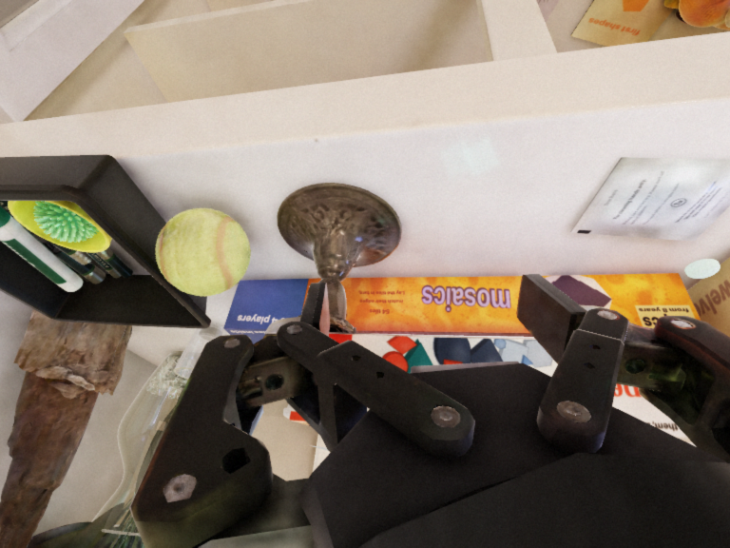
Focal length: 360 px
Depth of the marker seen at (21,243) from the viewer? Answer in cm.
About 28.6 cm.
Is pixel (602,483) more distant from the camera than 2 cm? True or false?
true
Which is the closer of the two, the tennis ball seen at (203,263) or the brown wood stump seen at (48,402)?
The tennis ball is nearer the lens.
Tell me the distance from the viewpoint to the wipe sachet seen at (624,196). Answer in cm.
Maybe 22.4 cm.
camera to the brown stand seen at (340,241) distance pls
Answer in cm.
Looks like 25.2 cm.
